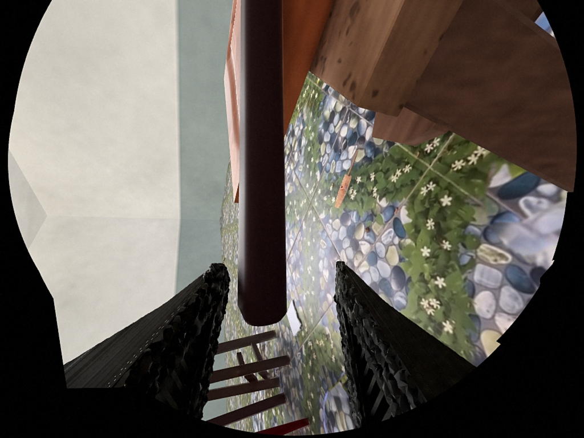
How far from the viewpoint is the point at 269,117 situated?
81 mm

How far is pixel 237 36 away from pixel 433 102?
0.166m

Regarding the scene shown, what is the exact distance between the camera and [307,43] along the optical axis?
0.330 feet

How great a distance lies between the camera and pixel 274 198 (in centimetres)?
8.2

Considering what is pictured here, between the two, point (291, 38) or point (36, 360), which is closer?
point (36, 360)

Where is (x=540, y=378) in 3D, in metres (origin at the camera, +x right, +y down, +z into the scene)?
(0.013, 0.008, 0.012)

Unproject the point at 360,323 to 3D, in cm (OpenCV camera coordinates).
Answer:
(2.1, 3.2, 7.1)

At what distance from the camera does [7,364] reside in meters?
0.012

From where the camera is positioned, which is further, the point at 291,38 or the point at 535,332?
the point at 291,38

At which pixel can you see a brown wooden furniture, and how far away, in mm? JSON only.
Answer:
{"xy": [250, 376], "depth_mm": 1167}

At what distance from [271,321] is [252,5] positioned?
4.31 inches

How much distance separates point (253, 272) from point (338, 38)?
93mm

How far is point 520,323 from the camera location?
0.012m

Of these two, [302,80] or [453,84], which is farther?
[302,80]

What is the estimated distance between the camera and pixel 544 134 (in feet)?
0.312

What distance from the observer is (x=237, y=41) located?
0.181 metres

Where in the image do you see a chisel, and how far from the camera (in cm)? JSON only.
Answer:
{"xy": [340, 199], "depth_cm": 77.3}

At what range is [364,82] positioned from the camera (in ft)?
0.241

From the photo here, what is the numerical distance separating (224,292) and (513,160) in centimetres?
14.2
